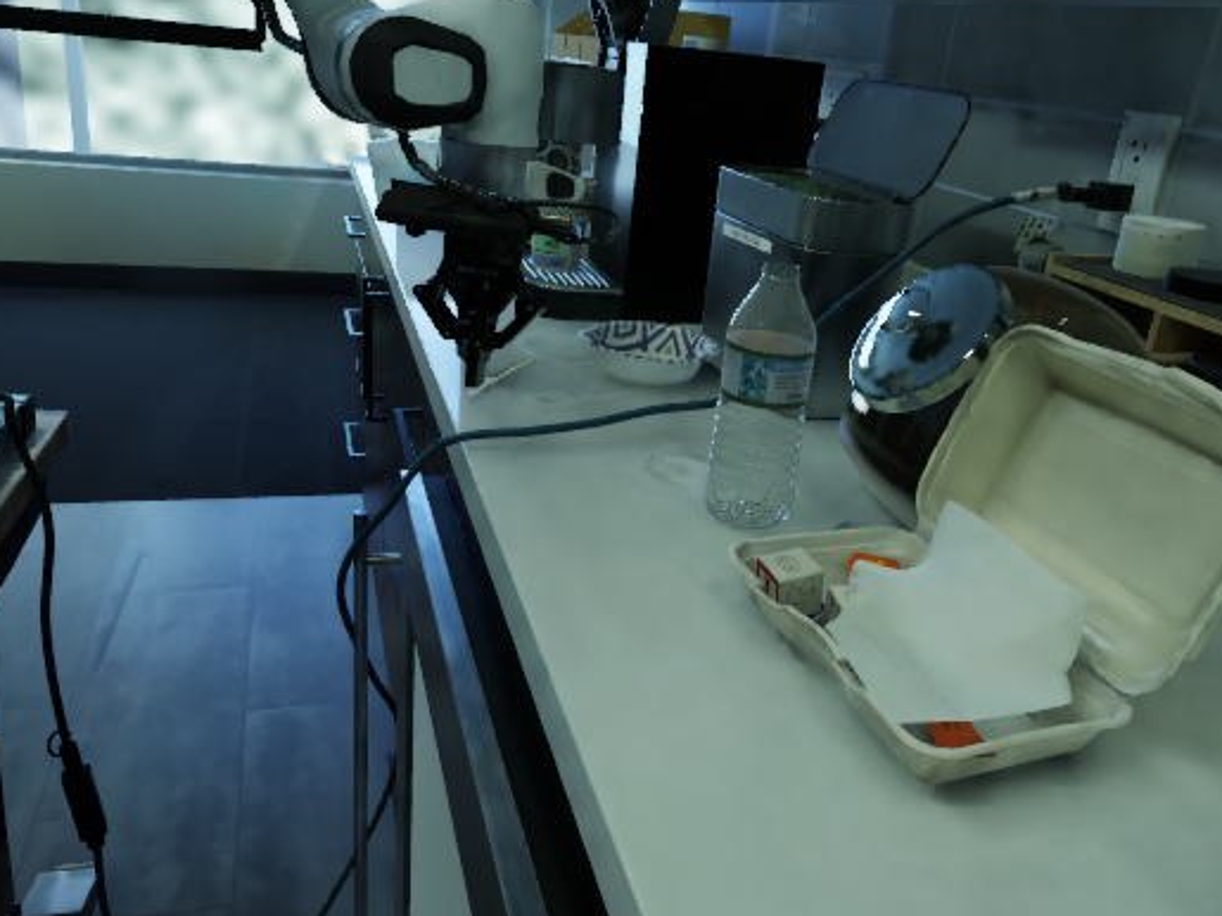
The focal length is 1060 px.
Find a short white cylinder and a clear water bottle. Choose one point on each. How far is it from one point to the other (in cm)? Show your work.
Short white cylinder: at (1152, 255), depth ≈ 86.1 cm
Clear water bottle: at (772, 383), depth ≈ 74.6 cm
Gap in the image plane ≈ 33.7 cm
Depth gap = 86.1 − 74.6 = 11.5 cm
Straight-line distance = √(gap in the image plane² + depth gap²) = √(33.7² + 11.5²) = 35.6 cm
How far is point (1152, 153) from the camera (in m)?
0.968
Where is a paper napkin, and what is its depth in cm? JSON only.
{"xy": [993, 594], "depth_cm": 60.8}
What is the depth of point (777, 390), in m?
0.748
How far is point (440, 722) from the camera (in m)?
0.723
